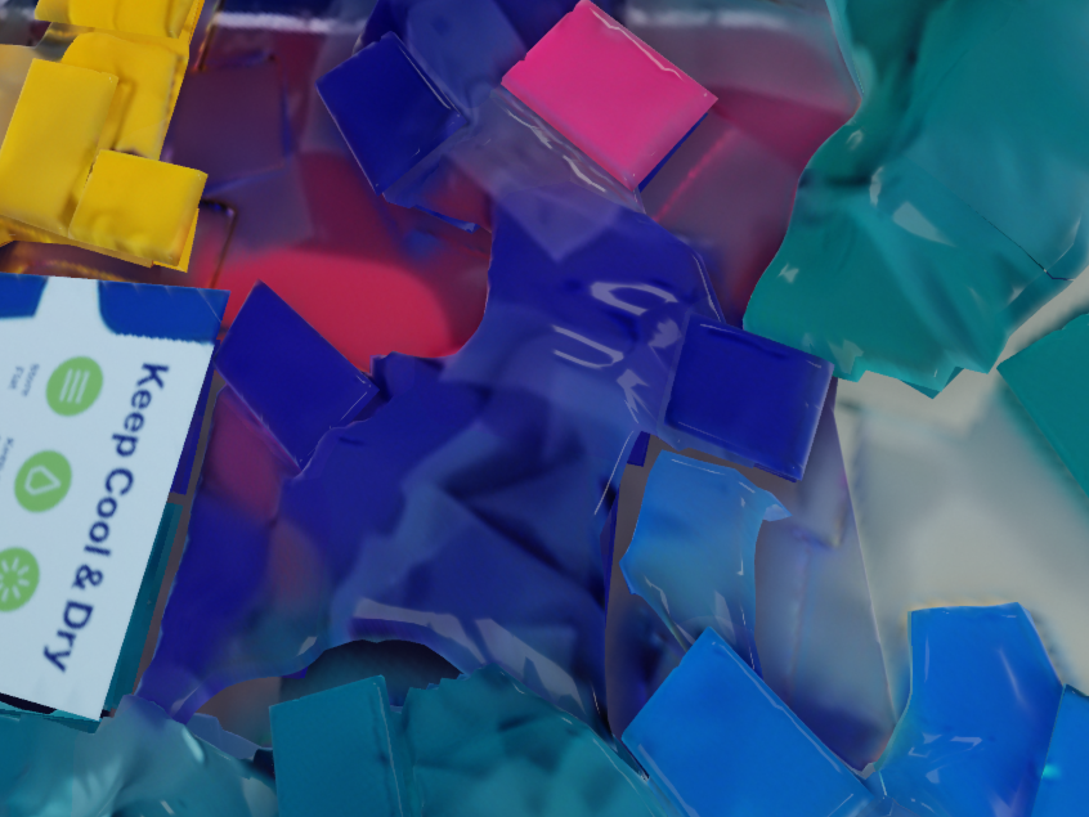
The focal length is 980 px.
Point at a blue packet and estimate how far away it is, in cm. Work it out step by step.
Location: (776, 811)
Edges: (682, 816), (792, 711)
Span in the image = sqrt((792 - 682)**2 + (816 - 711)**2) = 152 px
Actual span ~ 3.9 cm
Depth = focal length * actual span / span in the image = 980 * 3.9 / 152 = 25.1 cm
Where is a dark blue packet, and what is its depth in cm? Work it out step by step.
Location: (717, 400)
Edges: (675, 370), (818, 421)
Span in the image = sqrt((818 - 675)**2 + (421 - 370)**2) = 152 px
Actual span ~ 4.1 cm
Depth = focal length * actual span / span in the image = 980 * 4.1 / 152 = 26.4 cm
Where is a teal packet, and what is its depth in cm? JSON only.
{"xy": [341, 809], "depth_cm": 26.7}
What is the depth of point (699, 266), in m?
0.291
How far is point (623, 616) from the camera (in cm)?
28.4
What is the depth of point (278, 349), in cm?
31.2
